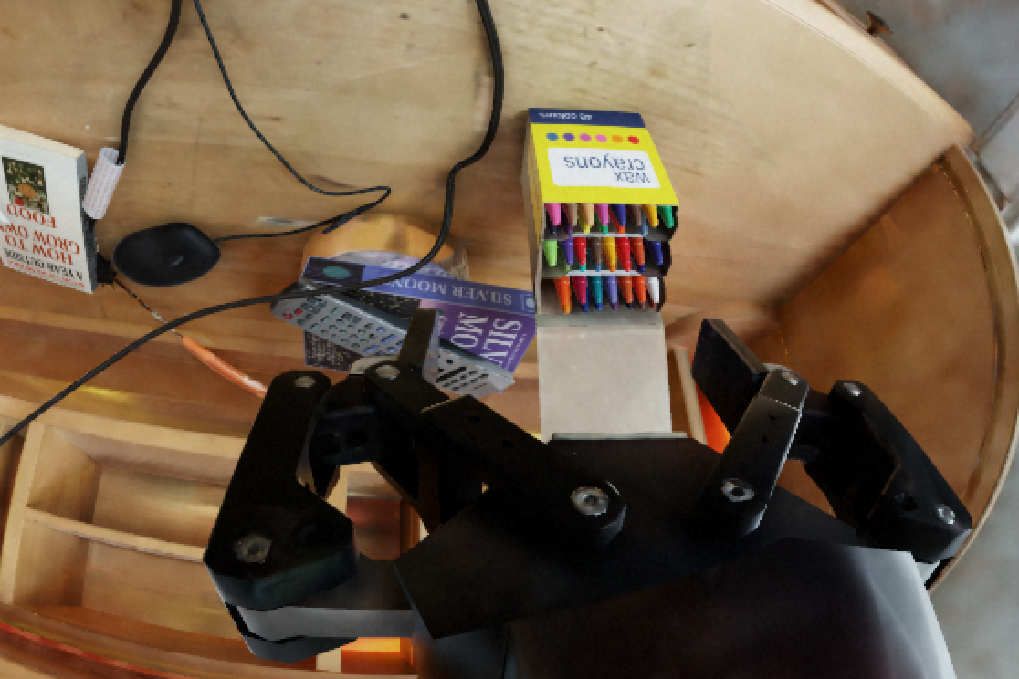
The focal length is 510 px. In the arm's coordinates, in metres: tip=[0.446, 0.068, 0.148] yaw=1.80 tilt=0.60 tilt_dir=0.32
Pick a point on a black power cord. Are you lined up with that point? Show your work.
Black power cord: pixel (106, 170)
Where the gripper would land, going straight down: (521, 64)
Gap right in the image ≈ -0.273 m
Gap up in the image ≈ -0.037 m
Image right, in the arm's axes = (cos(yaw), sin(yaw)) = (cos(1.80), sin(1.80)) = (-0.227, 0.974)
Image up, in the arm's axes = (-sin(yaw), cos(yaw)) = (-0.974, -0.227)
Move = gap right × image right + gap up × image up = -0.273 × (-0.227, 0.974) + (-0.037) × (-0.974, -0.227) = (0.098, -0.258) m
New position = tip + move = (0.446, 0.068) + (0.098, -0.258) = (0.544, -0.190) m
Length of the move = √(0.098² + (-0.258)²) = 0.276 m
Lined up (within 0.02 m)? 0.276 ≥ 0.02, so no
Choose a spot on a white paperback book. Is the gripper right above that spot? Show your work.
White paperback book: pixel (52, 230)
Where the gripper would land, going straight down: (521, 64)
Gap right in the image ≈ -0.375 m
Gap up in the image ≈ -0.092 m
Image right, in the arm's axes = (cos(yaw), sin(yaw)) = (cos(1.80), sin(1.80)) = (-0.227, 0.974)
Image up, in the arm's axes = (-sin(yaw), cos(yaw)) = (-0.974, -0.227)
Move = gap right × image right + gap up × image up = -0.375 × (-0.227, 0.974) + (-0.092) × (-0.974, -0.227) = (0.175, -0.344) m
New position = tip + move = (0.446, 0.068) + (0.175, -0.344) = (0.621, -0.276) m
Length of the move = √(0.175² + (-0.344)²) = 0.386 m
Lined up (within 0.02 m)? 0.386 ≥ 0.02, so no
